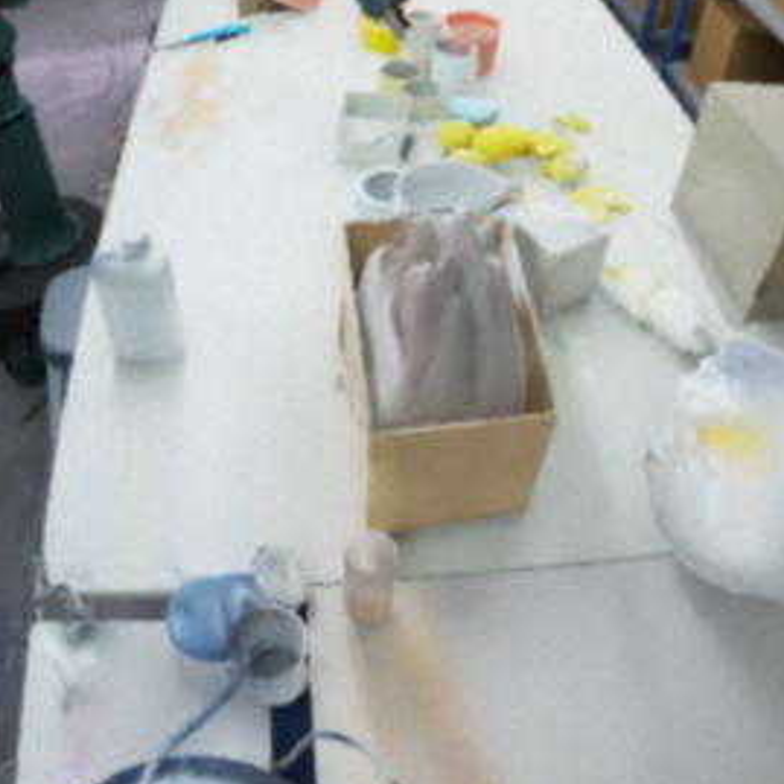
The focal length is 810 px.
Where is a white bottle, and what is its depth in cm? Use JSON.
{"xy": [147, 295], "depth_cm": 103.5}
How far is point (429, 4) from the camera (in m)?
1.941
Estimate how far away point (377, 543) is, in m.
0.819
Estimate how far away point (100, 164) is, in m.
2.789
